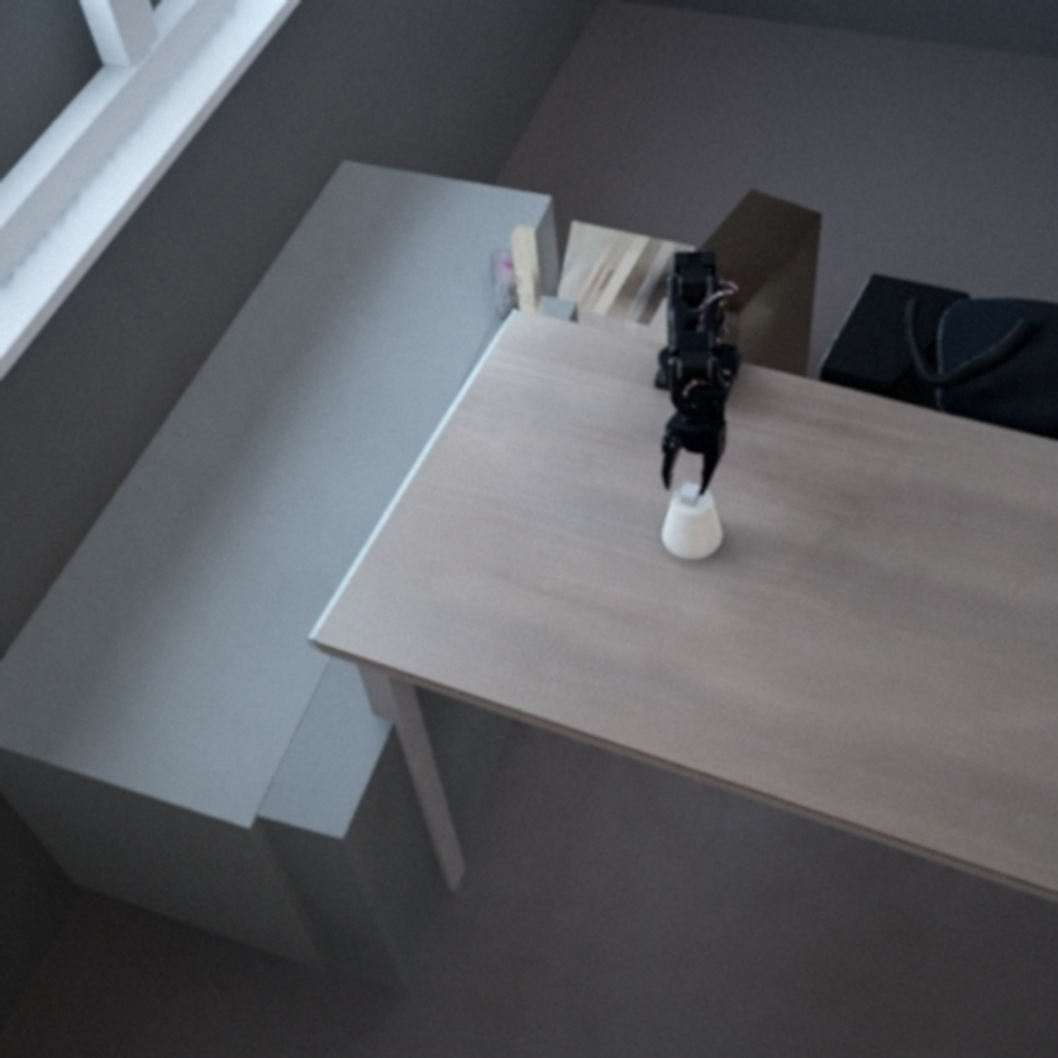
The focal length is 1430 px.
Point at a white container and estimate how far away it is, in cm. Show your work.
Position in the image: (678, 536)
Edge pixels: (666, 521), (720, 527)
Span in pixels = √((720 − 666)² + (527 − 521)²) = 54 px
True span ≈ 6.7 cm
Depth = focal length × true span ÷ span in pixels = 1430 × 6.7 ÷ 54 = 177.4 cm
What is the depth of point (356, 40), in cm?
256.6
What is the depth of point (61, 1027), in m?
2.214
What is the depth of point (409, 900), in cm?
210.3
